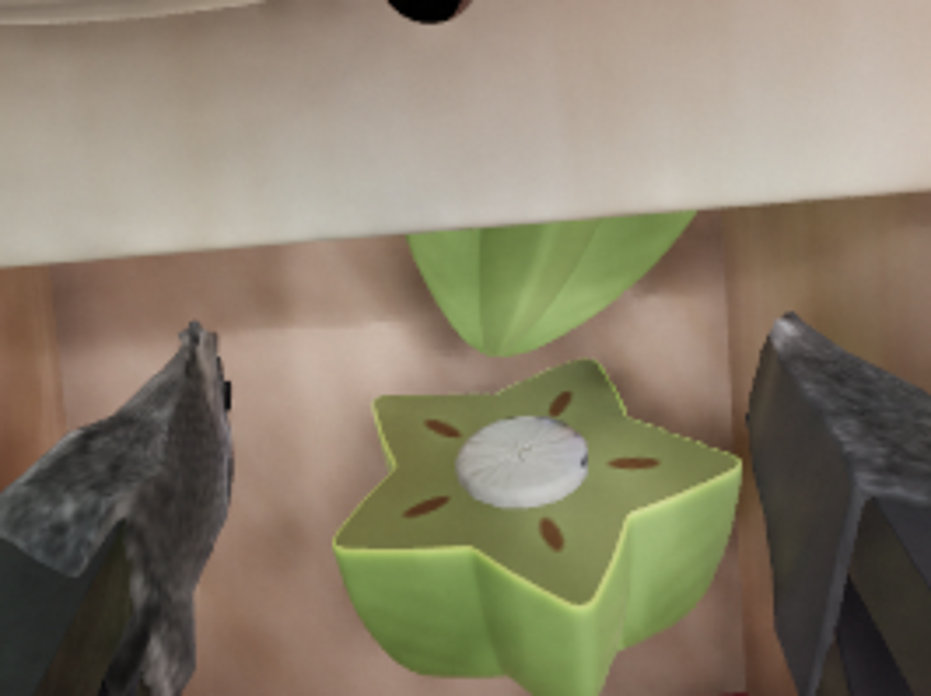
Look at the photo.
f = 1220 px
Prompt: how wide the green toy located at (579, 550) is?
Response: 47 mm

